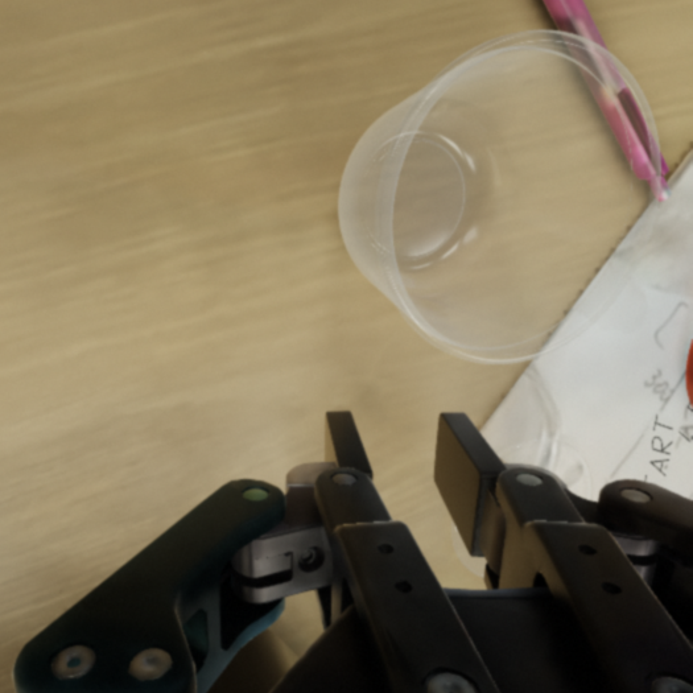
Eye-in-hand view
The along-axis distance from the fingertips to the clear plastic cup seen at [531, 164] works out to 8.0cm.
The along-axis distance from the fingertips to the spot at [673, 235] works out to 12.7cm.
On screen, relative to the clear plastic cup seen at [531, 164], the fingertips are lower.
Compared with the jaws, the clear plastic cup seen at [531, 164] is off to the right.
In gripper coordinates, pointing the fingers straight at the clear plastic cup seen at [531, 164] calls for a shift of 6.0cm right and 7.4cm up.
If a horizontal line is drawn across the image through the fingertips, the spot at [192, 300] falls above it.
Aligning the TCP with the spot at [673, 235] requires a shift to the right.
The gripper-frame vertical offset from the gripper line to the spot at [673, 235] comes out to 4.4cm up.
